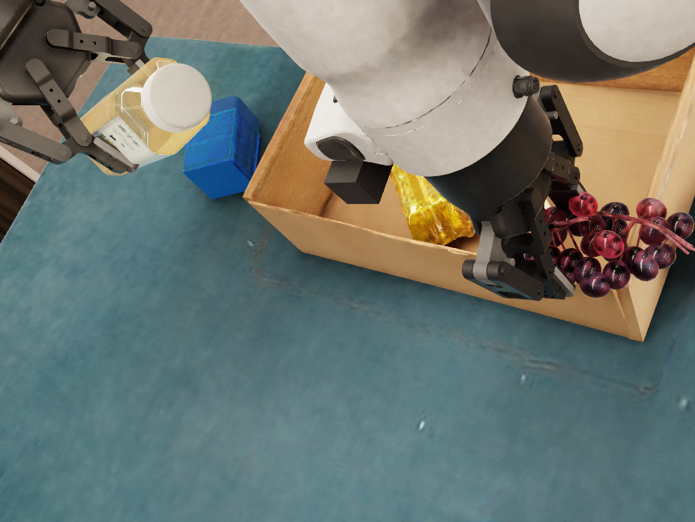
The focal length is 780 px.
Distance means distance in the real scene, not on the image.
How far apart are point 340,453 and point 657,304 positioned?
30.6 centimetres

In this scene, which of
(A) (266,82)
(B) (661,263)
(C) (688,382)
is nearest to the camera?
(B) (661,263)

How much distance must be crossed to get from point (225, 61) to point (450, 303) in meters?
0.496

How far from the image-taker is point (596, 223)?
522 millimetres

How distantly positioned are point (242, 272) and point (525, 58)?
60.9cm

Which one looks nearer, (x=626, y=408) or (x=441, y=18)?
(x=441, y=18)

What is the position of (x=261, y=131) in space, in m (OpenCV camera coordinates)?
(-0.105, -0.157, 0.941)

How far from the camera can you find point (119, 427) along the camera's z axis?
82.9cm

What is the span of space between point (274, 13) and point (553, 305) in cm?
41.2

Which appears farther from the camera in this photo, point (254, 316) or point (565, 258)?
point (254, 316)

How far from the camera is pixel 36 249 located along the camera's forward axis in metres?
1.016

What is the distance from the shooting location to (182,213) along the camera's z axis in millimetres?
934

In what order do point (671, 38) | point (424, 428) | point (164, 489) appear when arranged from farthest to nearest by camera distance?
point (164, 489)
point (424, 428)
point (671, 38)

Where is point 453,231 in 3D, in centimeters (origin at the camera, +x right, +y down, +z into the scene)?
(10.0, -2.8, 73.2)

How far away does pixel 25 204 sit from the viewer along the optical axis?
106.7 centimetres

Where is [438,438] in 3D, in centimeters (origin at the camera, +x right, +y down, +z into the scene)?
(8.0, 15.5, 68.1)

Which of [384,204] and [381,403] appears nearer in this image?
[381,403]

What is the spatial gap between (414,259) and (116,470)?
38.9cm

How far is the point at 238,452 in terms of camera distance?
756 millimetres

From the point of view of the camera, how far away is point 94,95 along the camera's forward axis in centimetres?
111.4

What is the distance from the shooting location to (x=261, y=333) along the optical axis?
808 millimetres

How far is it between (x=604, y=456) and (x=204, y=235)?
0.502m

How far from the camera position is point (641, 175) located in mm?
709
